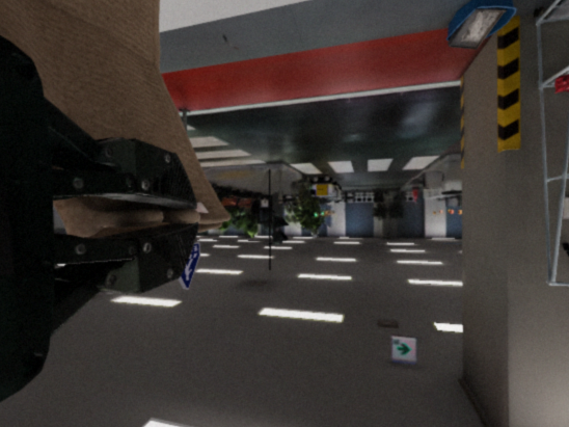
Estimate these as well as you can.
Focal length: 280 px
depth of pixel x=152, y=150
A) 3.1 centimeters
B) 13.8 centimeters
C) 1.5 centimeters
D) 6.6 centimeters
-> B) 13.8 centimeters
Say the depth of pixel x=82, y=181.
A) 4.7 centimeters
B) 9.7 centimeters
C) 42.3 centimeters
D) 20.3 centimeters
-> B) 9.7 centimeters
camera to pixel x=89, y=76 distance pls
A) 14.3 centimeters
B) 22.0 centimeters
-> B) 22.0 centimeters
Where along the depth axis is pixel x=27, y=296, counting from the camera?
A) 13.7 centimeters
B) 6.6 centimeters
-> B) 6.6 centimeters
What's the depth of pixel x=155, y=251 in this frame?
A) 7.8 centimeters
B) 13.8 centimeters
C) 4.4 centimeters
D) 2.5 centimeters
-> B) 13.8 centimeters
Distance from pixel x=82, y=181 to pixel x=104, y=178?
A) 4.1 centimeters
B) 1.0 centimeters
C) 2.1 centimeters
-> B) 1.0 centimeters
